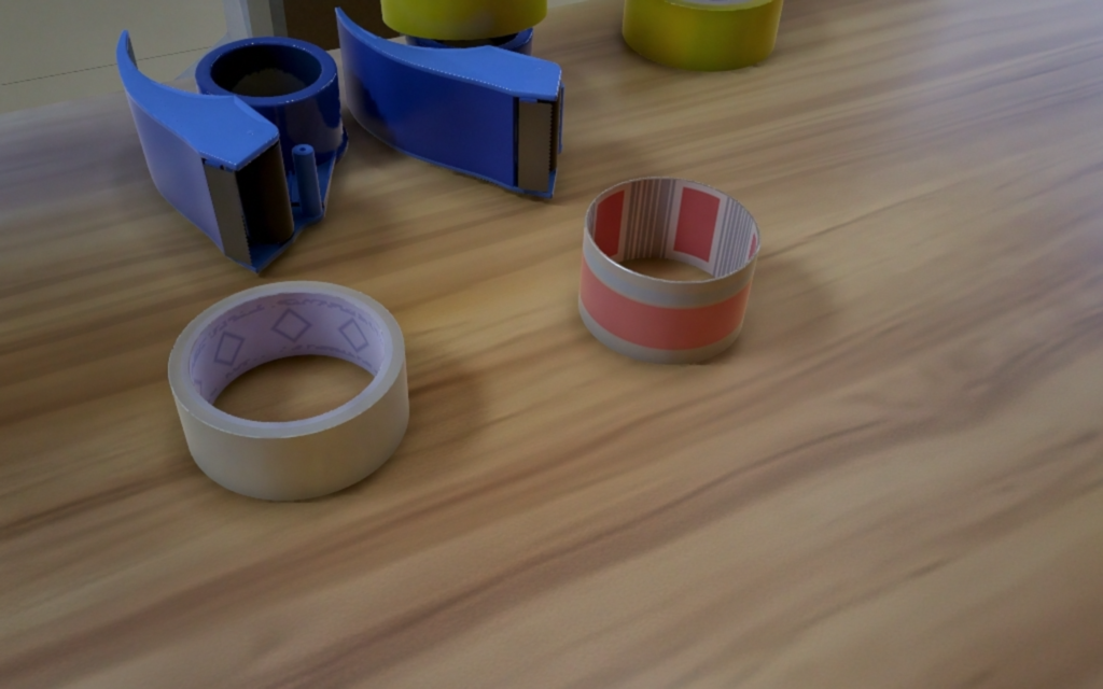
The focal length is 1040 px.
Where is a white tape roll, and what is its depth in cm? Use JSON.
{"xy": [239, 338], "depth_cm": 43.7}
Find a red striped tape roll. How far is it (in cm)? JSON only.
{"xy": [683, 231], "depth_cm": 50.7}
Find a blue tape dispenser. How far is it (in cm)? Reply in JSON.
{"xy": [449, 103], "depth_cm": 53.6}
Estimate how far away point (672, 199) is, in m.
0.496
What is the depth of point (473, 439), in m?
0.428
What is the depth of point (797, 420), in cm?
44.3
